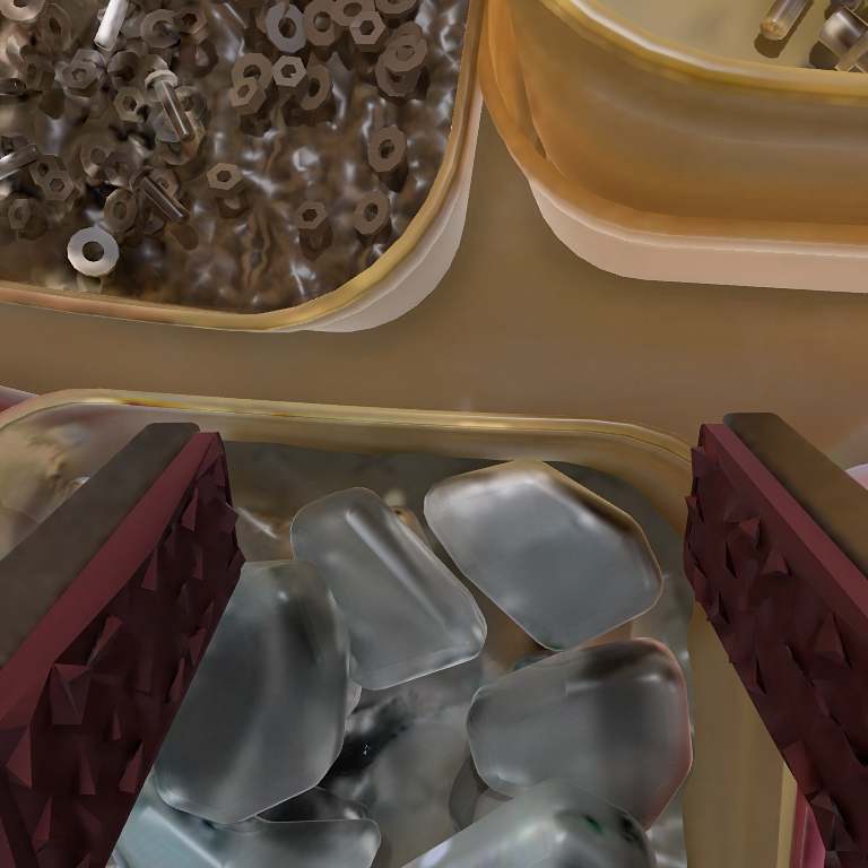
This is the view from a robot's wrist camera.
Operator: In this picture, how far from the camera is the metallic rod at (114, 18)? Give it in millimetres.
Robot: I'd say 178 millimeters.
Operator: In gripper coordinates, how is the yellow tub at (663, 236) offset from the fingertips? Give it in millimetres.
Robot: Shift 35 millimeters to the right, 18 millimeters up and 62 millimeters forward.
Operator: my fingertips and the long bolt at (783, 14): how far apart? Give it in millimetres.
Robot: The long bolt at (783, 14) is 122 millimeters away.
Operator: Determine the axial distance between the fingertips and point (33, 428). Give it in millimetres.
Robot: I'd say 65 millimeters.
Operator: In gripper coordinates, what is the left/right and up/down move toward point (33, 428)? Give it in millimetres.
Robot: In the gripper's own frame, pointing the fingers straight at point (33, 428) calls for a shift of 82 millimeters to the left and 20 millimeters down.
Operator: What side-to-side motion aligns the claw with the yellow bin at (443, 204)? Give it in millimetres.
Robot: 2 millimeters to the left.
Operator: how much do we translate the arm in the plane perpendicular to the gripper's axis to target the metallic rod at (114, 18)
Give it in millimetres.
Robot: Move the gripper 83 millimeters to the left and 59 millimeters up.
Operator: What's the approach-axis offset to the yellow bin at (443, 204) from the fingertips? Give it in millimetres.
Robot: Close to 62 millimeters.
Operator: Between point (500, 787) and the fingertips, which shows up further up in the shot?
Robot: In the shot, the fingertips appear further up.
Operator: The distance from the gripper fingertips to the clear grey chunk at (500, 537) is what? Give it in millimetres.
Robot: Roughly 55 millimeters.
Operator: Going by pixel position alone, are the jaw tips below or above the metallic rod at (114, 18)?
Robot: The jaw tips appear below the metallic rod at (114, 18) in the image.
